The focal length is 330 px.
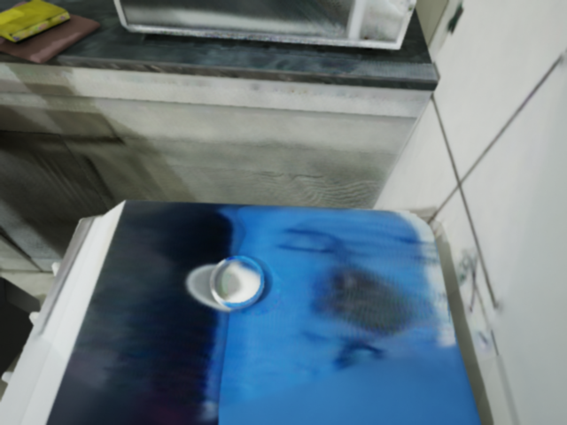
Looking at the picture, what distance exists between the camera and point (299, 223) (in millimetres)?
450

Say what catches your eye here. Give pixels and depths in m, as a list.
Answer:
- yellow sponge (38, 16): 0.594 m
- pink cloth (62, 36): 0.593 m

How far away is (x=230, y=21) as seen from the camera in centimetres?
56.7

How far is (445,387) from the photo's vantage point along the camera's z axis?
34.0 cm

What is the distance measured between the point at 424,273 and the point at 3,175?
1.032m

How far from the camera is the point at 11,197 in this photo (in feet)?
3.070

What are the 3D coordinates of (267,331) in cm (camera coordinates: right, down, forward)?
(-1.7, 13.4, 36.8)

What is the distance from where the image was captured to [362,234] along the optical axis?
43.9 cm

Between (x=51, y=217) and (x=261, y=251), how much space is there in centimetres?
91.1

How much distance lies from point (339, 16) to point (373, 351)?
1.715ft

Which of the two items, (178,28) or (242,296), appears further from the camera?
(178,28)

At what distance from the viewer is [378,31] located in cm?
57.8

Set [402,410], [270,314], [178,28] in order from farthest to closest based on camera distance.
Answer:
[178,28]
[270,314]
[402,410]

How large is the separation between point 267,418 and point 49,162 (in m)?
0.817

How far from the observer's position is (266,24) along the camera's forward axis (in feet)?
1.866

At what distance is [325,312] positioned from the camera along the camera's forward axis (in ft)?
1.239

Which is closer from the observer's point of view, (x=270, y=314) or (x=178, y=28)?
(x=270, y=314)

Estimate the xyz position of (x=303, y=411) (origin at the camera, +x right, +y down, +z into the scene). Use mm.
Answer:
(20, 197, 324)
